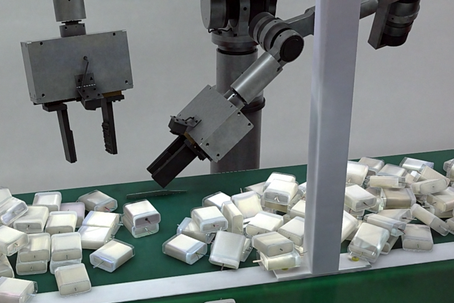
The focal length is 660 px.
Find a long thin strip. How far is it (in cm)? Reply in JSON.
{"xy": [159, 193], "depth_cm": 112.3}
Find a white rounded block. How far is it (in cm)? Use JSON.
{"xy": [220, 256], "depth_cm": 92.4}
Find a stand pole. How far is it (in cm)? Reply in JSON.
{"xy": [333, 163], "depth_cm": 83.3}
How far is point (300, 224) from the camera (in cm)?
96.5
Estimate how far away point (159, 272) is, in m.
0.925
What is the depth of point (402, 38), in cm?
125.0
